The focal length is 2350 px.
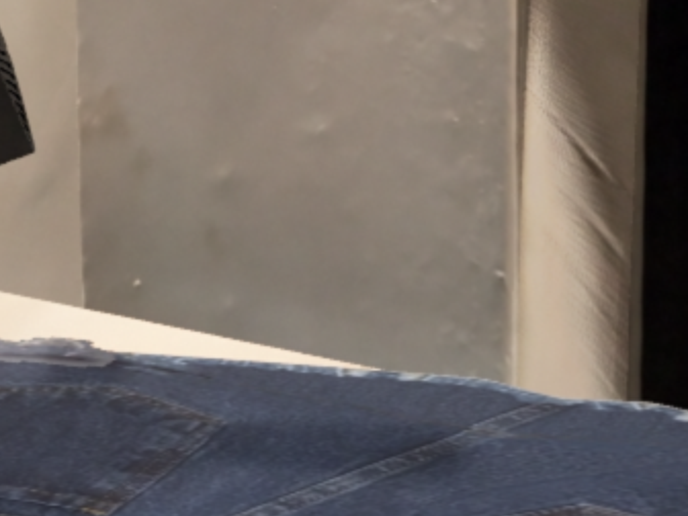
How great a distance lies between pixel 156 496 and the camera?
29.27 inches

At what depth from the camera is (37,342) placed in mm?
932

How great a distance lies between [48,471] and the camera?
76.7 cm

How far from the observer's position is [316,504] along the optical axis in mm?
738

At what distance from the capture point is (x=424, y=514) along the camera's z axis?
73.0 cm

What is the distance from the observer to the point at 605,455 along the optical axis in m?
0.79
